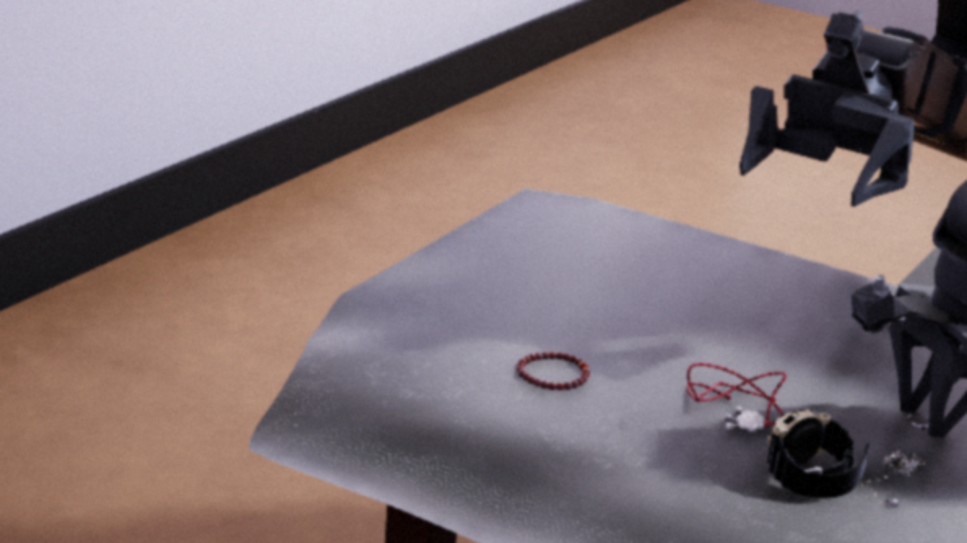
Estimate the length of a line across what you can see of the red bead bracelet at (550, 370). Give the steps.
Actual span ≈ 6.0 cm
Edge pixels: (517, 370), (588, 370)
Apparent span = 588 - 517 = 71 px
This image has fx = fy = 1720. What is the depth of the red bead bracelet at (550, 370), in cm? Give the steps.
Distance from the camera = focal length × actual span / apparent span = 1720 × 6.0 / 71 = 145.4 cm
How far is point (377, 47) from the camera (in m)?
3.077
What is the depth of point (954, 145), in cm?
183.0
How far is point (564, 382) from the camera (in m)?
1.414
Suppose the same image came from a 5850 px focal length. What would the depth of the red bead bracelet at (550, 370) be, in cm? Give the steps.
Distance from the camera = focal length × actual span / apparent span = 5850 × 6.0 / 71 = 494.4 cm
